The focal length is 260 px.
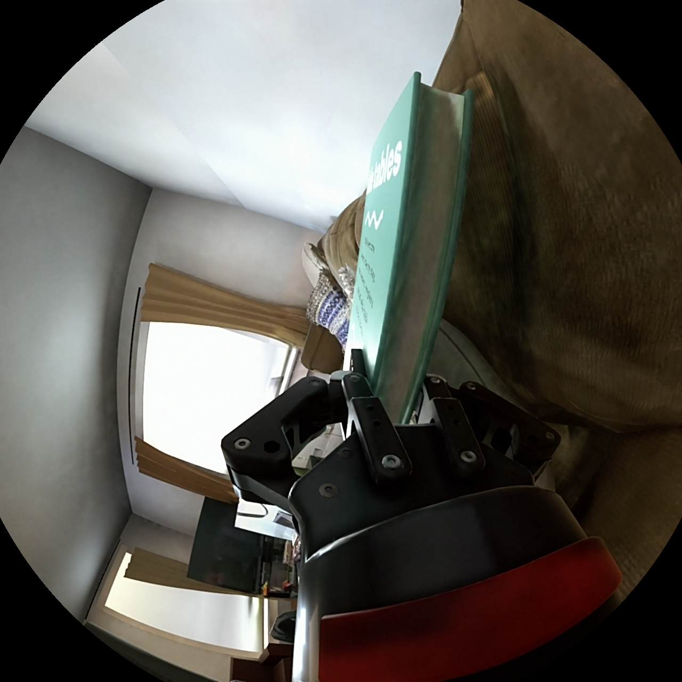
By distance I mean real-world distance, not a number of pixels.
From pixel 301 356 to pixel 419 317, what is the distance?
67.15 inches

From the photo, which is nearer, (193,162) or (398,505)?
(398,505)

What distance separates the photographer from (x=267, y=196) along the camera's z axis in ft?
4.245

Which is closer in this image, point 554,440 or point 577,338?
point 554,440

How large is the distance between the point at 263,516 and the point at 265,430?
1.879 m

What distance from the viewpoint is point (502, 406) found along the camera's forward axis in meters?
0.103

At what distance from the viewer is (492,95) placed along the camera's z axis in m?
0.081

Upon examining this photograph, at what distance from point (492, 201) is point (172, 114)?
0.895m

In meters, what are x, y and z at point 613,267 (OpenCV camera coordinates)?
(0.111, -0.030, 0.064)

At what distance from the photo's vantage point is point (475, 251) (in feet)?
0.576

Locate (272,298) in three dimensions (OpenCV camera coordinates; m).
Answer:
(-0.544, -0.341, 2.036)

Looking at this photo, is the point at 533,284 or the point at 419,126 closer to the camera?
the point at 419,126

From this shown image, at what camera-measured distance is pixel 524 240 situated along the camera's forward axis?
11.1cm

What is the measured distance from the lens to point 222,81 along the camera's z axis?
32.5 cm

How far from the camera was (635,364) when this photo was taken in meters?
0.070

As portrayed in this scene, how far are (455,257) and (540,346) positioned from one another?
11.4 centimetres

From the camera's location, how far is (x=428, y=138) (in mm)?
79

